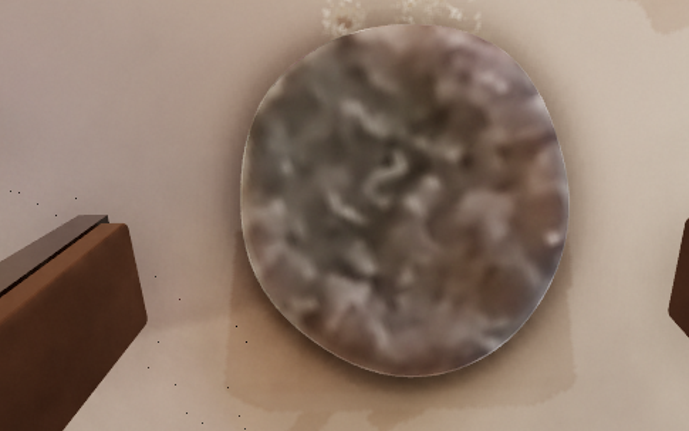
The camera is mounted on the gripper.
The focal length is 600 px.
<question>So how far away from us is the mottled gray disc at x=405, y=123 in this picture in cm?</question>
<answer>11.2 cm</answer>
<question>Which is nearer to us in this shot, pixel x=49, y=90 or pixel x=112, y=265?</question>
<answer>pixel x=112, y=265</answer>
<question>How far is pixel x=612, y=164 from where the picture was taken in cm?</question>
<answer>11.7 cm</answer>
